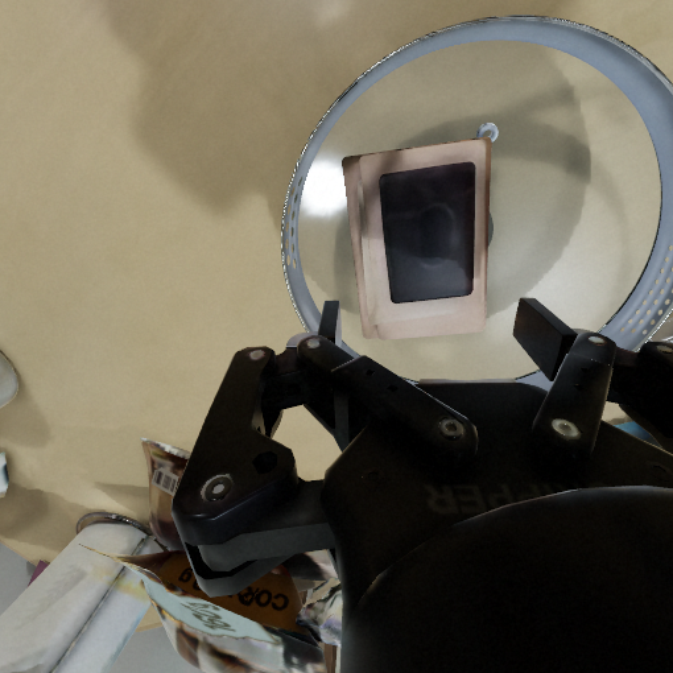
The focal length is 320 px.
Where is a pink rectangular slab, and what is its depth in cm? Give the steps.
Pixel: (433, 280)
Edge pixels: (416, 146), (438, 335)
Size in pixels = sqrt((438 - 416)^2 + (335 - 146)^2) = 190 px
Actual size ≈ 11.2 cm
Distance = focal length * actual size / size in pixels = 320 * 11.2 / 190 = 18.9 cm
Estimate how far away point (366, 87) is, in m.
0.16
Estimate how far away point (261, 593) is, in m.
0.35
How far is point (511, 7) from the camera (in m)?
0.18
